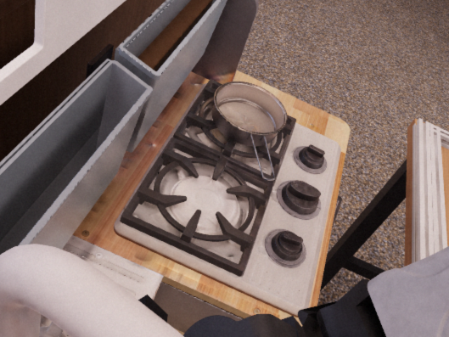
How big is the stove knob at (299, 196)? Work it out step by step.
Actual size: about 4.7 cm
Opposite edges: (282, 188), (317, 205)
Size in the image = sqrt((317 - 282)^2 + (205 - 188)^2) = 39 px
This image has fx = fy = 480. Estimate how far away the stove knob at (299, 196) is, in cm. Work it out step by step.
Depth = focal length * actual size / size in the image = 480 * 4.7 / 39 = 57.8 cm
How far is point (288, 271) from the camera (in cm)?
51.3
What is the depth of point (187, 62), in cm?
54.9
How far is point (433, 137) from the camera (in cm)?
77.9
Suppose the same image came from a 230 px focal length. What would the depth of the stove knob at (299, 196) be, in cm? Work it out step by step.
Depth = focal length * actual size / size in the image = 230 * 4.7 / 39 = 27.7 cm
